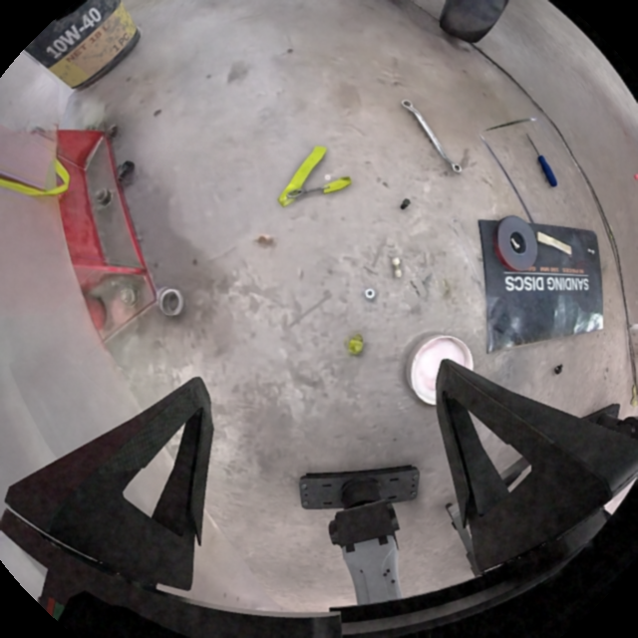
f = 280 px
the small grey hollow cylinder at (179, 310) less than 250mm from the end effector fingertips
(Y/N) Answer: N.
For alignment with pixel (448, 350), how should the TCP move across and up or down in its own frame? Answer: 207mm to the right, then 171mm down.
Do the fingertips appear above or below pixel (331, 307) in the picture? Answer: Below.
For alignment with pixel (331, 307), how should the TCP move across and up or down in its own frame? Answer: 28mm to the right, then 119mm down.
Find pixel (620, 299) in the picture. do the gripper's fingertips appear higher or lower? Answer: Lower.
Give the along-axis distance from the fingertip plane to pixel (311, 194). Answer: About 360mm.
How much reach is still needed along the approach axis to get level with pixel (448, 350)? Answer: About 230mm.
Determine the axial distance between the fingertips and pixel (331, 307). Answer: About 277mm.
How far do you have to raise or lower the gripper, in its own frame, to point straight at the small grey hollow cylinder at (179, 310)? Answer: 116mm down.
